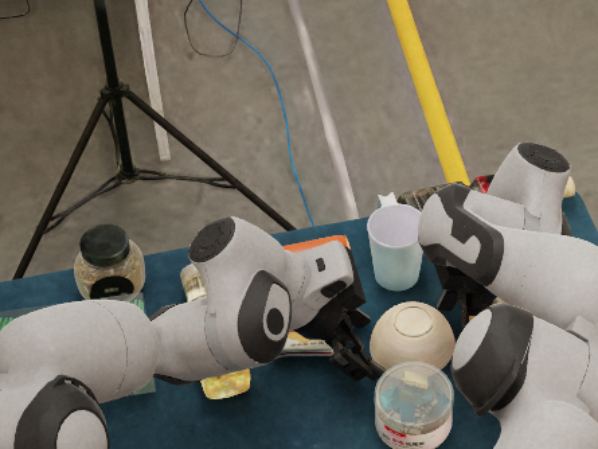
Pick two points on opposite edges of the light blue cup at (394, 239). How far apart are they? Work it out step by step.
Physical span ≈ 13.7 cm
Edges: (391, 192), (398, 290)
Span in the image = √((398 - 391)² + (290 - 192)²) = 98 px
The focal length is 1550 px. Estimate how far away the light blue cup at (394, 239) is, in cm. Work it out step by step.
Depth = focal length · physical span / span in the image = 1550 · 13.7 / 98 = 216.7 cm
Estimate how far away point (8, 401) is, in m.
1.494
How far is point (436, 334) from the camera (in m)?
2.071
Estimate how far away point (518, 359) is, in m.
1.452
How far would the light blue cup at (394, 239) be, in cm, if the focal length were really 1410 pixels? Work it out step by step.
Depth = focal length · physical span / span in the image = 1410 · 13.7 / 98 = 197.1 cm
